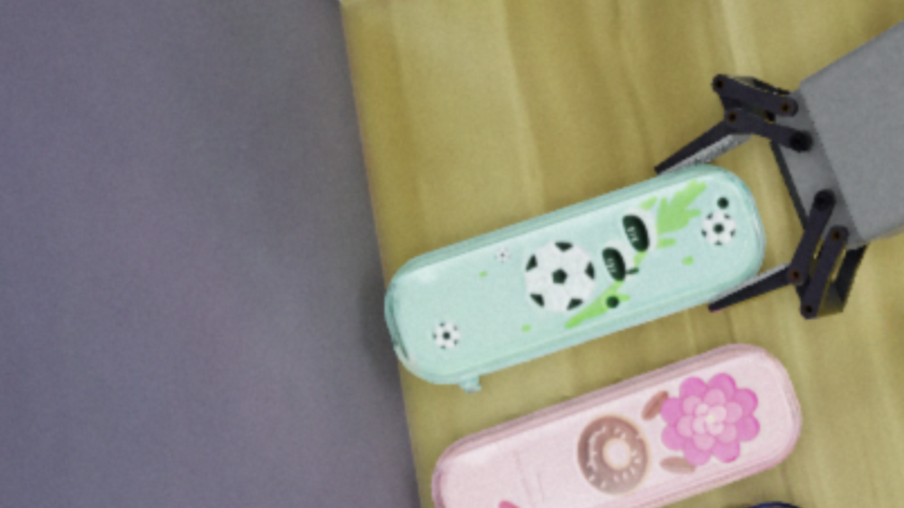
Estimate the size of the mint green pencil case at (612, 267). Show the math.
Physical size ~ 21.7 cm
Edges: (393, 341), (759, 219)
Apparent size = sqrt((759 - 393)**2 + (341 - 219)**2) = 386 px
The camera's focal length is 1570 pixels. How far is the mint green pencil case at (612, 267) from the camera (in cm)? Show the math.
Distance from the camera = focal length * physical size / apparent size = 1570 * 21.7 / 386 = 88.3 cm
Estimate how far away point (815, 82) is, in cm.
83.2
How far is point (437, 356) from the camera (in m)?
0.886
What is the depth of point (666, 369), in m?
0.932
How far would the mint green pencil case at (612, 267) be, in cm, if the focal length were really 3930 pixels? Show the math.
Distance from the camera = focal length * physical size / apparent size = 3930 * 21.7 / 386 = 220.9 cm
